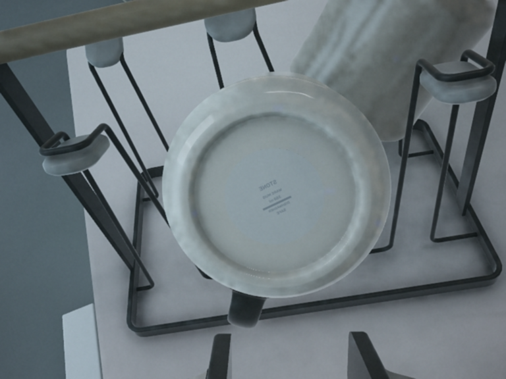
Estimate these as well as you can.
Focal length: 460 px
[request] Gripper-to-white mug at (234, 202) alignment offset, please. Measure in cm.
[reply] left 2.1 and up 5.7
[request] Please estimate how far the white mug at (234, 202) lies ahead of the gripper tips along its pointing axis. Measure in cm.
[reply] 0.8
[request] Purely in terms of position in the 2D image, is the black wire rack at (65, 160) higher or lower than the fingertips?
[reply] higher
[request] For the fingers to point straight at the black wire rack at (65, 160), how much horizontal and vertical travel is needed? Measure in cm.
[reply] left 8.7 and up 7.1
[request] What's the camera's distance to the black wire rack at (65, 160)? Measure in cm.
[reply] 17.9
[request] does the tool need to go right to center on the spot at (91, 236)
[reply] no
